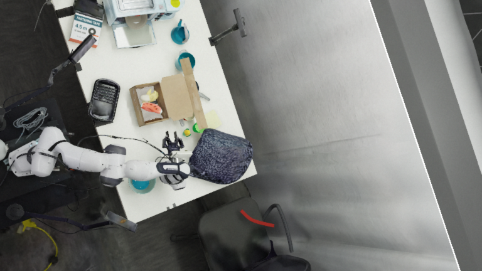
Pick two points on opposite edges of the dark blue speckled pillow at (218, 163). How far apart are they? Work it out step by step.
True size ≈ 32.2 cm
Edge pixels: (213, 182), (228, 133)
Size in pixels = √((228 - 213)² + (182 - 133)²) = 51 px
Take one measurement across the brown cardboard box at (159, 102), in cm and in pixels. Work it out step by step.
True size ≈ 39.8 cm
Edge pixels: (134, 109), (198, 92)
Size in pixels = √((198 - 134)² + (109 - 92)²) = 66 px
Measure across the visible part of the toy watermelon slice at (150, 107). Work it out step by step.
True size ≈ 12.9 cm
Edge pixels: (140, 104), (161, 110)
Size in pixels = √((161 - 140)² + (110 - 104)²) = 22 px
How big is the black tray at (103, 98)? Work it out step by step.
True size ≈ 26.0 cm
Edge pixels: (99, 121), (109, 79)
Size in pixels = √((109 - 99)² + (121 - 79)²) = 43 px
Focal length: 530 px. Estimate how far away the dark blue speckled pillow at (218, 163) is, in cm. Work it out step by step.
Depth = focal length × true size / size in pixels = 530 × 32.2 / 51 = 334.6 cm
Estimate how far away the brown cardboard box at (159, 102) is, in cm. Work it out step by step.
Depth = focal length × true size / size in pixels = 530 × 39.8 / 66 = 319.6 cm
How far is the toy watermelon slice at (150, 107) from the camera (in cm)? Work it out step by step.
Depth = focal length × true size / size in pixels = 530 × 12.9 / 22 = 310.8 cm
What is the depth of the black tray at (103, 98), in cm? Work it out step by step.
Depth = focal length × true size / size in pixels = 530 × 26.0 / 43 = 320.5 cm
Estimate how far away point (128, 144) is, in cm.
318.5
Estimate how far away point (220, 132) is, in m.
3.326
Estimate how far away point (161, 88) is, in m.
3.198
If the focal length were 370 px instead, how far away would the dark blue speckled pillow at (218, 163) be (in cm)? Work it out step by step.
Depth = focal length × true size / size in pixels = 370 × 32.2 / 51 = 233.6 cm
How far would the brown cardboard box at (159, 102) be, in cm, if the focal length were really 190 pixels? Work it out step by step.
Depth = focal length × true size / size in pixels = 190 × 39.8 / 66 = 114.6 cm
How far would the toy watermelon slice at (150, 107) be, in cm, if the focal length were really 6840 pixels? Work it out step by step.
Depth = focal length × true size / size in pixels = 6840 × 12.9 / 22 = 4010.7 cm
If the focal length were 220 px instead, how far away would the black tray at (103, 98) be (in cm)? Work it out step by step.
Depth = focal length × true size / size in pixels = 220 × 26.0 / 43 = 133.0 cm
